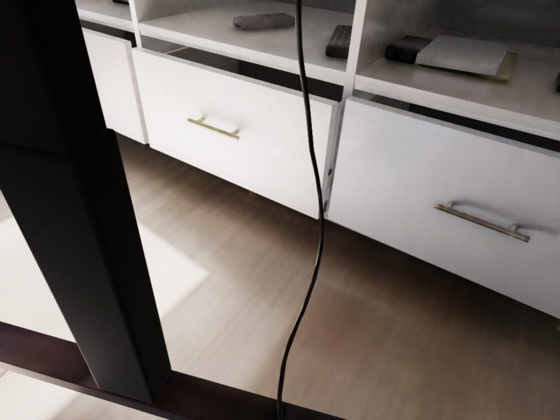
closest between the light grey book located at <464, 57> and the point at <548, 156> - the point at <548, 156>
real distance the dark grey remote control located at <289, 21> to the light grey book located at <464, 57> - 40.4 centimeters
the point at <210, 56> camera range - 104.6 centimeters
